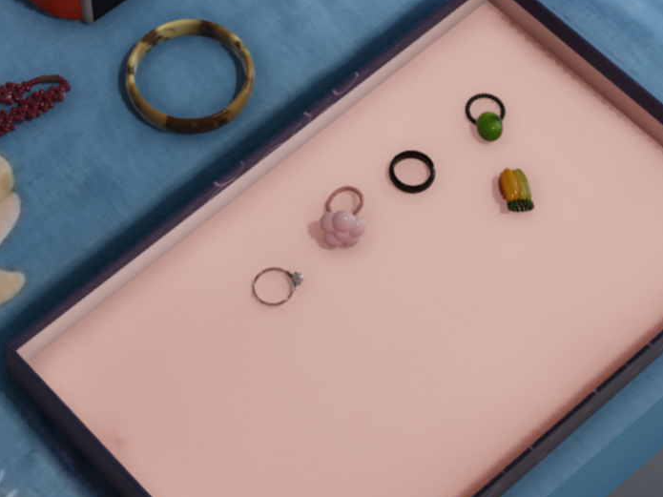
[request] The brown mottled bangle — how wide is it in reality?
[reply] 2.4 in wide.
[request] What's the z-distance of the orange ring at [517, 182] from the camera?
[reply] Roughly 38.1 in.
